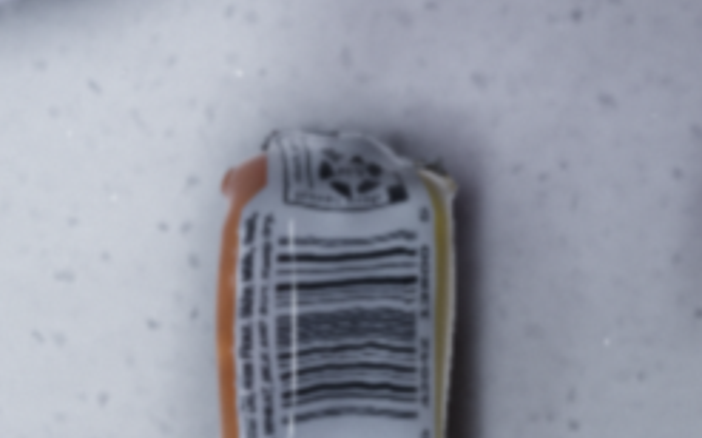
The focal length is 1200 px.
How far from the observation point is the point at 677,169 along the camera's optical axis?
0.235 metres

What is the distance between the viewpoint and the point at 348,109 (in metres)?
0.232

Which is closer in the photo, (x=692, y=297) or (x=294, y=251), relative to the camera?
(x=294, y=251)

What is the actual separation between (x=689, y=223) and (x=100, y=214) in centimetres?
11.5

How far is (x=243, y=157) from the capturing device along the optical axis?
0.232 m

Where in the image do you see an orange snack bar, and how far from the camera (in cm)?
(302,331), 20.8 cm

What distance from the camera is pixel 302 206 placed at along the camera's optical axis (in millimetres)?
210

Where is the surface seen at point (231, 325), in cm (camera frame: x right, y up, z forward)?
(-2.1, -1.9, 21.2)

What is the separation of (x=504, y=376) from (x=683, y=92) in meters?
0.065

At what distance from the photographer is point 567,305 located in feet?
0.773

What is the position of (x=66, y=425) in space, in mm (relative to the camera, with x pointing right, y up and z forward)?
(-56, -41, 234)

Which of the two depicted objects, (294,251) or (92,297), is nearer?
(294,251)

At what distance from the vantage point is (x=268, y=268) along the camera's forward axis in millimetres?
209

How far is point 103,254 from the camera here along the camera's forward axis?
9.16 inches

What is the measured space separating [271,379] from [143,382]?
0.037 m

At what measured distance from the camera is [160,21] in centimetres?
23.0

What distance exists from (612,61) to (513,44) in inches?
0.77
